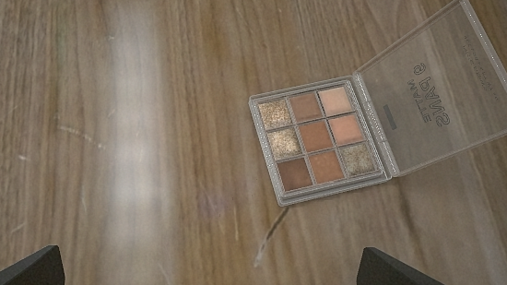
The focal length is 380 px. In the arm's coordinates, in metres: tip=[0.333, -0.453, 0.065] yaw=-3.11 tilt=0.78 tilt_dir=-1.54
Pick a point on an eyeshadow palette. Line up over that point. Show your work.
Eyeshadow palette: at (305, 148)
Where the gripper would land: (208, 273)
Error right in the picture ~ 0.056 m
Error up in the picture ~ 0.068 m
Picture right, in the arm's axes = (cos(yaw), sin(yaw)) = (cos(-3.11), sin(-3.11)) = (-1.000, -0.032)
Picture up, in the arm's axes = (-sin(yaw), cos(yaw)) = (0.032, -1.000)
Move = error right * picture right + error up * picture up = 0.056 * (-1.000, -0.032) + 0.068 * (0.032, -1.000) = (-0.054, -0.070) m
Goal = tip + move = (0.333, -0.453) + (-0.054, -0.070) = (0.279, -0.523) m
Length of the move = sqrt((-0.054)**2 + (-0.070)**2) = 0.088 m
Already lined up (within 0.02 m)? 0.088 >= 0.02, so no
